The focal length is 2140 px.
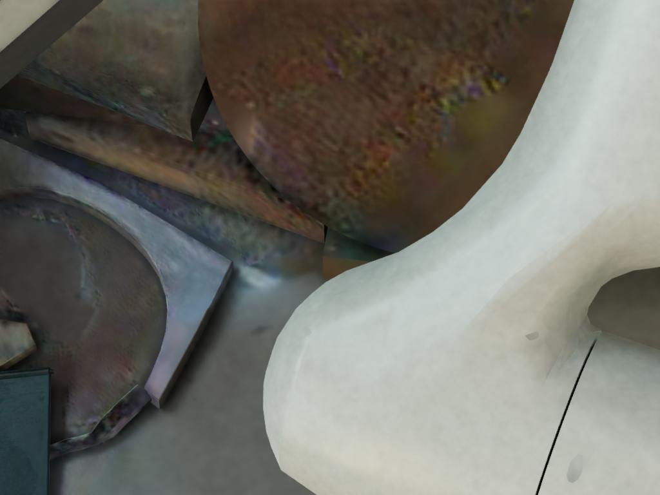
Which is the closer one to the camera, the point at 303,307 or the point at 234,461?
the point at 303,307

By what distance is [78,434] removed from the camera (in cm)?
127.2

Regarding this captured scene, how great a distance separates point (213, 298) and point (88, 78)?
0.154m

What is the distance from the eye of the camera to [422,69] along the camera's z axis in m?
1.232

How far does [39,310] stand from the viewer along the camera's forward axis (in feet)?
4.316

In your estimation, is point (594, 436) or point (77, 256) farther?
point (77, 256)

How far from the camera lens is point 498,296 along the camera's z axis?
84.5 cm

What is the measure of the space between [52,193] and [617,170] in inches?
23.05

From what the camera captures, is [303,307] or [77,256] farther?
[77,256]

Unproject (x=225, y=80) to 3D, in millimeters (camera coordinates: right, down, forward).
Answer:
(-61, -98, 1252)

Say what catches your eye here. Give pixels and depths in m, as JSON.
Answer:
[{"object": "pale board offcut", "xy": [196, 270], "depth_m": 1.315}, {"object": "mottled curved strip", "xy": [136, 397], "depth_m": 1.270}]

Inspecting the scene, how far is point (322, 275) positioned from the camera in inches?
52.23

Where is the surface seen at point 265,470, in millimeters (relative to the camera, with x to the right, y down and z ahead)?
(-38, 131, 1259)

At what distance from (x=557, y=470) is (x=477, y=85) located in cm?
43.3

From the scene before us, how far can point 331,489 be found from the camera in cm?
88.2

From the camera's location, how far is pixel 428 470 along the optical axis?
2.793ft

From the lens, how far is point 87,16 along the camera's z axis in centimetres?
127.9

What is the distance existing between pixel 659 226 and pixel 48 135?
2.003 ft
